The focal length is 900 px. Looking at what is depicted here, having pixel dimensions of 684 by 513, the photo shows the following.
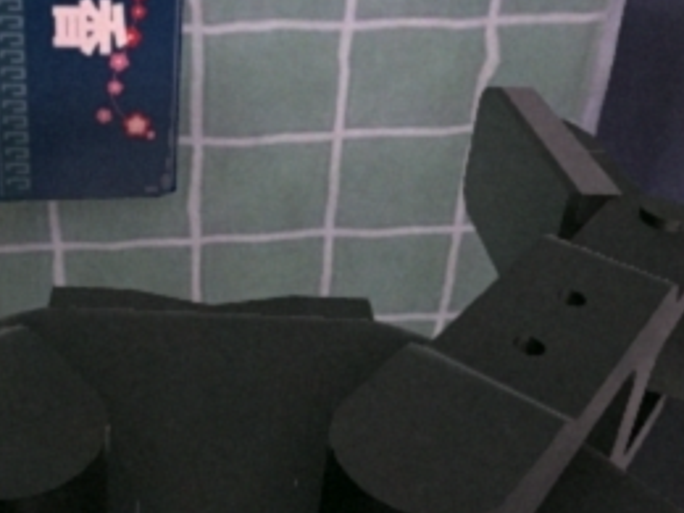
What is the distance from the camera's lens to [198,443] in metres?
0.070

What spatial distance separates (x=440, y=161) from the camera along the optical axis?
32.2 centimetres

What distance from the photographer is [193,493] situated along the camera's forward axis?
0.218 feet

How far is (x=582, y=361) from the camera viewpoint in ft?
0.249

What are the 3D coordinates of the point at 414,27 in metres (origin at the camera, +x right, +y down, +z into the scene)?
(0.023, -0.074, 0.290)

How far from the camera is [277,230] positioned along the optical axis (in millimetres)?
321

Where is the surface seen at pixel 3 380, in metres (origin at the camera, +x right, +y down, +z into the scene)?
(-0.023, 0.009, 0.061)

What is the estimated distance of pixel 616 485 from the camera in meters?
0.074

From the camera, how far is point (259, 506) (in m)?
0.066

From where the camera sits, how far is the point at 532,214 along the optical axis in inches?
4.91

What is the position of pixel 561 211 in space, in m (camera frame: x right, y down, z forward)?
(0.026, -0.006, 0.116)

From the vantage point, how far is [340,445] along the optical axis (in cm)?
6.0

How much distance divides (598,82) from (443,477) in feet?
0.928
